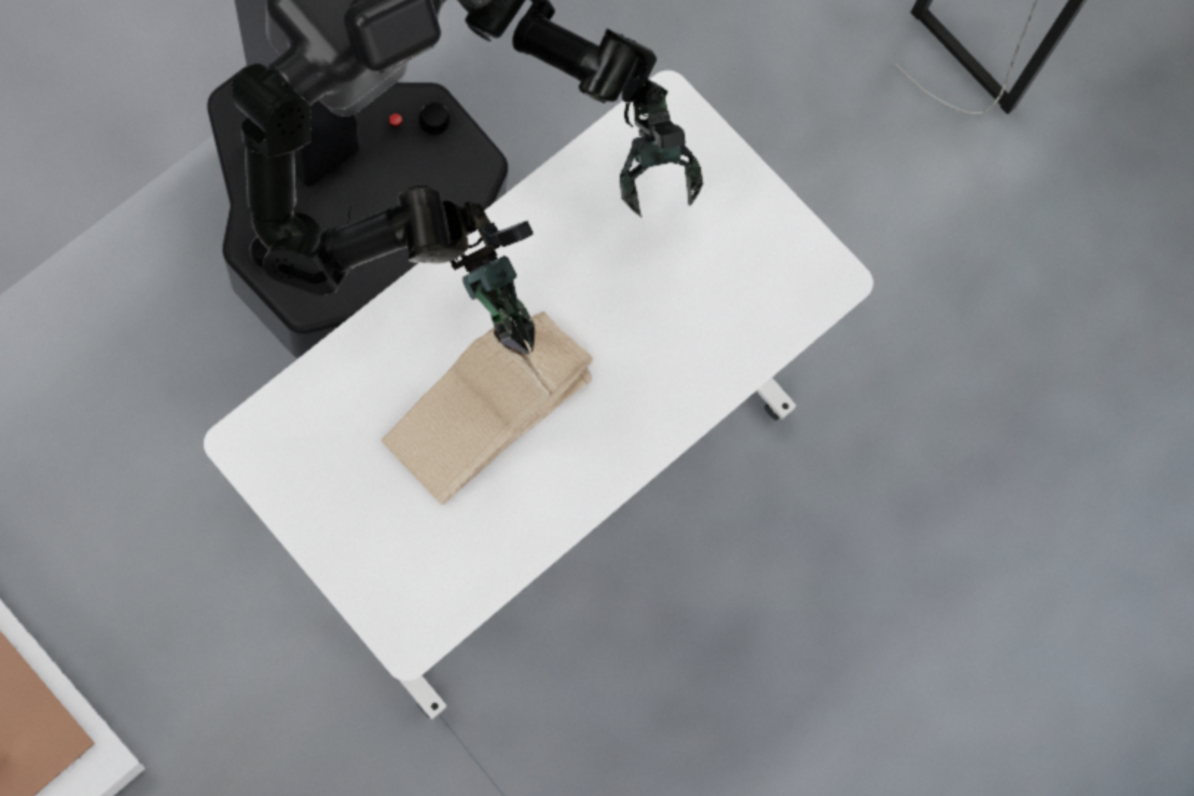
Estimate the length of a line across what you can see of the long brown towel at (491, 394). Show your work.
Actual span ≈ 39.2 cm
Edges: (406, 466), (565, 333)
Apparent span = √((565 − 406)² + (466 − 333)²) = 207 px
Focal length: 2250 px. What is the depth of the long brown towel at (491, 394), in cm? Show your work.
Depth = focal length × actual span ÷ apparent span = 2250 × 39.2 ÷ 207 = 426.1 cm
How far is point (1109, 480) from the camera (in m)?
5.027
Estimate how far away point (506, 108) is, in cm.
527.6
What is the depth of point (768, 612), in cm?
490.9
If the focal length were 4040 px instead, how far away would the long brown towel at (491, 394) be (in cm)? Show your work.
Depth = focal length × actual span ÷ apparent span = 4040 × 39.2 ÷ 207 = 765.1 cm
